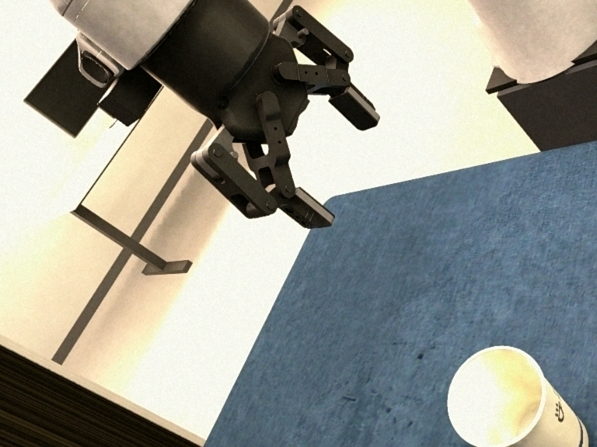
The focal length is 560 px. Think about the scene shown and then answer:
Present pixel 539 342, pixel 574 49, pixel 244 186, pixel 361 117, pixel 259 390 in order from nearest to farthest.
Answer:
pixel 244 186, pixel 361 117, pixel 539 342, pixel 574 49, pixel 259 390

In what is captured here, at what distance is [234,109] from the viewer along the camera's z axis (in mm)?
349

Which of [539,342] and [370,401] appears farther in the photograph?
[370,401]

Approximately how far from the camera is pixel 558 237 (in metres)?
0.54

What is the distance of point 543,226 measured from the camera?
22.16 inches

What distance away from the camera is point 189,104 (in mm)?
355

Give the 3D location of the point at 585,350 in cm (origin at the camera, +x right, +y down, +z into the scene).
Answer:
(23.3, 10.3, 45.5)

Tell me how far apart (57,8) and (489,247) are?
468mm

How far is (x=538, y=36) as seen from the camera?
26.28 inches

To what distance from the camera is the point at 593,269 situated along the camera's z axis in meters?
0.49

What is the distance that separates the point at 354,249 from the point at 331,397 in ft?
0.73

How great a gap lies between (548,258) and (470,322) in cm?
9.6

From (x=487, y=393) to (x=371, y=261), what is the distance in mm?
320

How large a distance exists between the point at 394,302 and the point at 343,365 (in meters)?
0.10

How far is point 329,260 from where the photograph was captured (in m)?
0.81

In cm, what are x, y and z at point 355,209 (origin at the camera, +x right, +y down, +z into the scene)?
(8.6, -2.1, 84.5)

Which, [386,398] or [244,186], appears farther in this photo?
[386,398]

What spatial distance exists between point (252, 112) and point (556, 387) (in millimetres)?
329

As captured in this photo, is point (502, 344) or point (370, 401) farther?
point (370, 401)

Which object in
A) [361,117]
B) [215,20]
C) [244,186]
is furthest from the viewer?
[361,117]

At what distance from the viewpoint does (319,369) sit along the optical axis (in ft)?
2.25

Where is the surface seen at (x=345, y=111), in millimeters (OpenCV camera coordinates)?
(36, -85, 427)

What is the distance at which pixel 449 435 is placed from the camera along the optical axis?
1.639 ft
